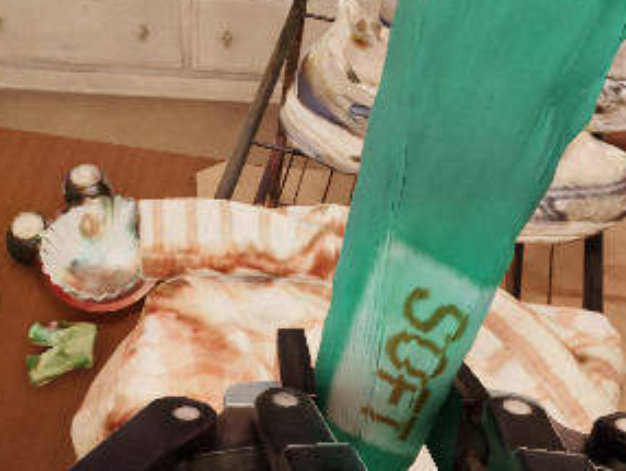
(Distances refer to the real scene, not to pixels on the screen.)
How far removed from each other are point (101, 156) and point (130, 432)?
93.3cm

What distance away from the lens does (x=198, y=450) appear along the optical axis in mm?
111

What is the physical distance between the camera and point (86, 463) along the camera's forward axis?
0.097m

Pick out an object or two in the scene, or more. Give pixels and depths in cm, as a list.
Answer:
- white fluted container (106,255): 84.2 cm

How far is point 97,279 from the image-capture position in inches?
32.15

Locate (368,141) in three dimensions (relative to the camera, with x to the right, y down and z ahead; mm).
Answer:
(8, -14, 108)

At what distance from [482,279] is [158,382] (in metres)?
0.314

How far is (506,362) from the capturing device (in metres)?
0.413

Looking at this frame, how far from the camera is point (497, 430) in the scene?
0.120m

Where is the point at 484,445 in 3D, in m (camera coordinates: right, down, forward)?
(0.032, 0.040, 0.128)

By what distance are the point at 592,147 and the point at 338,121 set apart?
181 millimetres

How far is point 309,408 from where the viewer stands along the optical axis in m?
0.121

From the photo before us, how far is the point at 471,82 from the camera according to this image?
0.097m

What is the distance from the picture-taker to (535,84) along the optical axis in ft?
0.322
